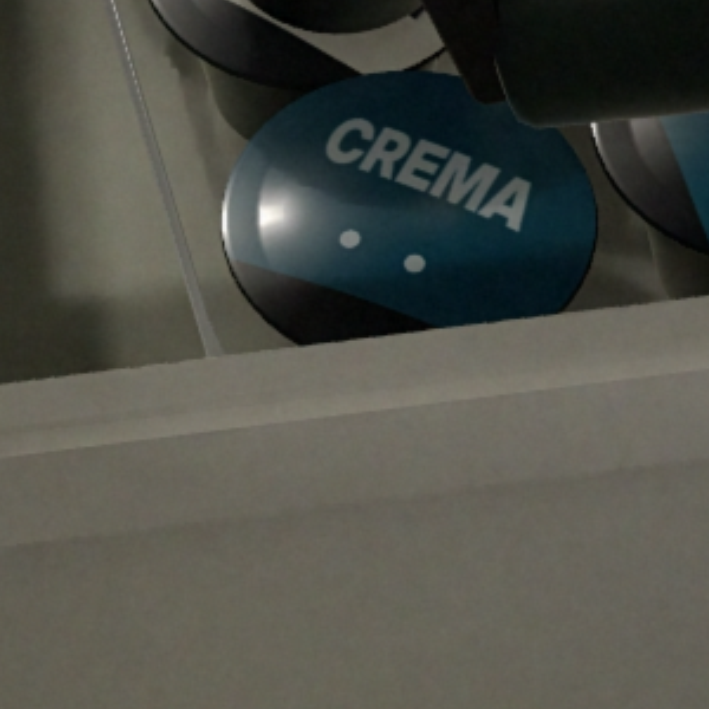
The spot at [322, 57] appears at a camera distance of 564 millimeters.
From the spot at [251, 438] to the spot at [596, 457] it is 29 millimeters.
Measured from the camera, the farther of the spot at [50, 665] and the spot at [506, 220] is the spot at [506, 220].
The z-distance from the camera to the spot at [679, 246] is 555 millimeters.
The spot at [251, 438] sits 420 millimeters from the camera.
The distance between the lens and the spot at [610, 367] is 419 millimeters.
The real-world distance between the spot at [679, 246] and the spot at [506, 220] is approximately 20 millimeters.
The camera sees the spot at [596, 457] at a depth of 428 millimeters.
